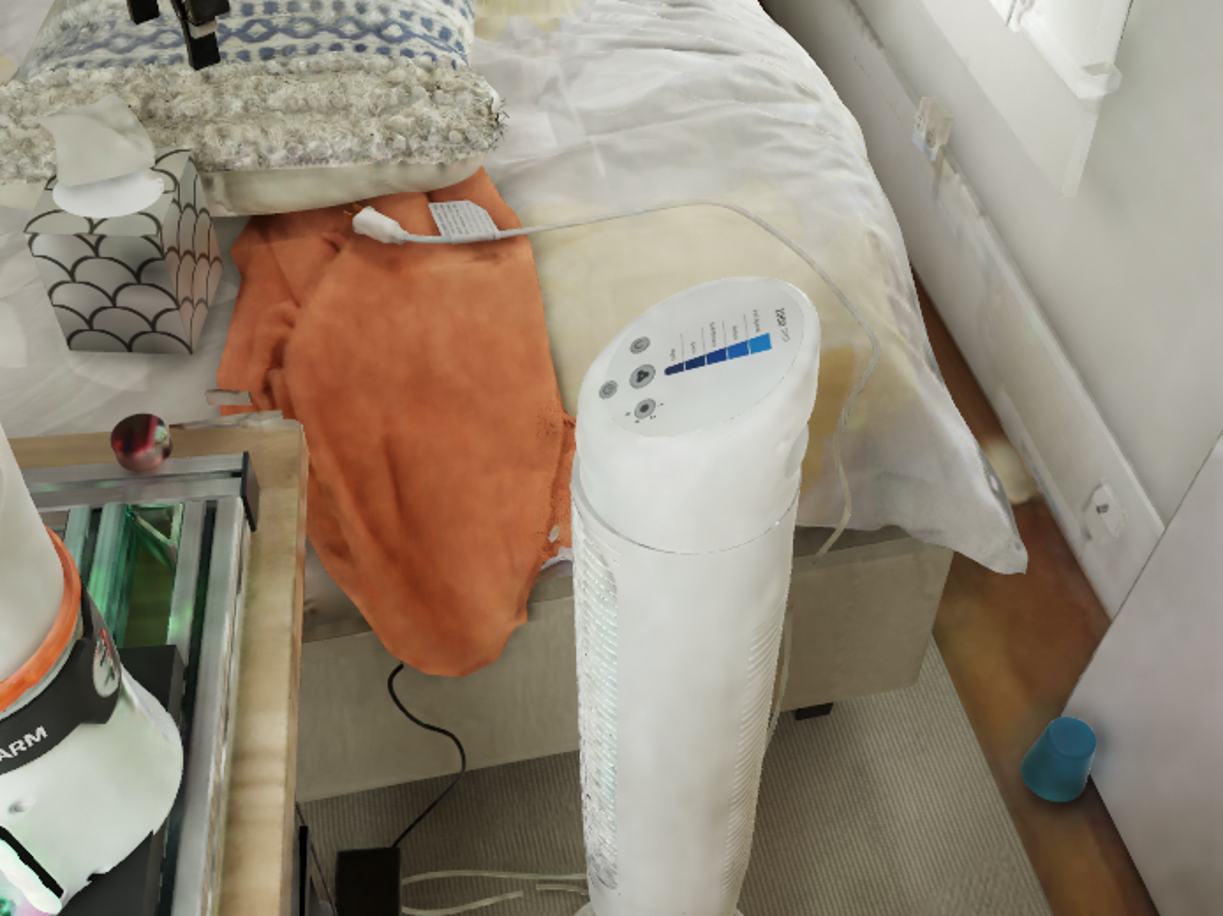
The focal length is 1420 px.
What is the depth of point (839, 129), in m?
1.441
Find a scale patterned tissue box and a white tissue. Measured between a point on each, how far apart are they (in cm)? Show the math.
Scale patterned tissue box: at (155, 224), depth ≈ 112.8 cm
White tissue: at (97, 127), depth ≈ 116.8 cm
Difference in the image plane ≈ 10.6 cm
Depth difference = 116.8 - 112.8 = 4.0 cm
Total distance = sqrt(difference in the image plane^2 + depth difference^2) = sqrt(10.6^2 + 4.0^2) = 11.3 cm
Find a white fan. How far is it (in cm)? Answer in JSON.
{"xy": [707, 353], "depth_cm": 76.2}
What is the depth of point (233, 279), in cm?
129.4
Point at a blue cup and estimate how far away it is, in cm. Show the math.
Position in the image: (1070, 765)
Edge pixels: (1045, 799), (1072, 717)
Apparent span = sqrt((1072 - 1045)^2 + (799 - 717)^2) = 86 px
True span ≈ 10.4 cm
Distance = focal length * true span / apparent span = 1420 * 10.4 / 86 = 171.7 cm
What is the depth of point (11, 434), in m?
1.181
